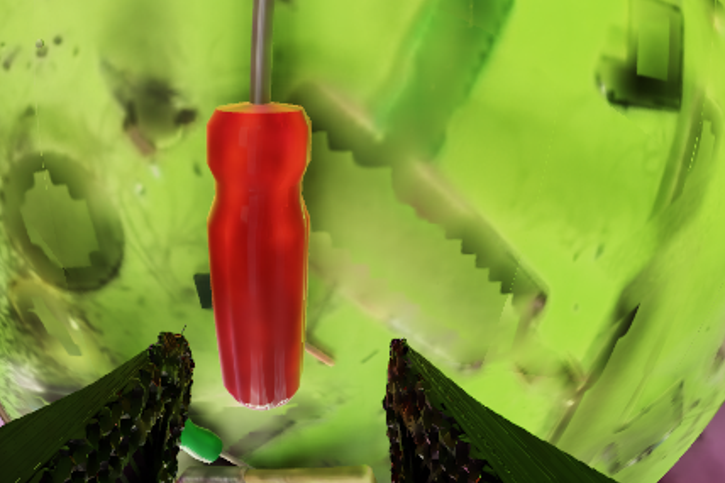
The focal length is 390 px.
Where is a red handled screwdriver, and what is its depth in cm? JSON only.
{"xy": [273, 312], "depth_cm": 11.8}
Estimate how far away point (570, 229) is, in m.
0.142
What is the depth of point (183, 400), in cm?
9.2
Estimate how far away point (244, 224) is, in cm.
10.4
